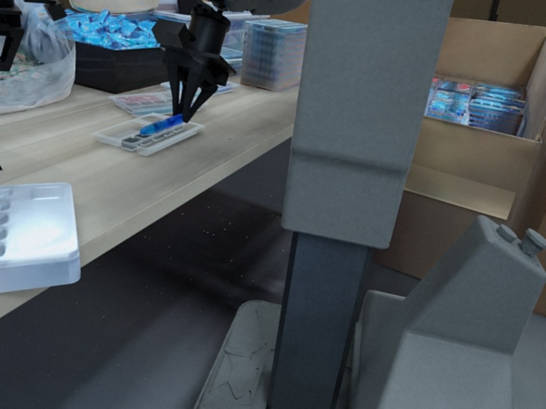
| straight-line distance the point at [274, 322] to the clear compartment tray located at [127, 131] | 56.6 cm |
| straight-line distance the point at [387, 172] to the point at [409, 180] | 58.2 cm |
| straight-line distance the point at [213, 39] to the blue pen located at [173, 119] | 13.4 cm |
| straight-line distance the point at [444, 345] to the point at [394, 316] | 10.8 cm |
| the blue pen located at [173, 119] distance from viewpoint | 70.8 cm |
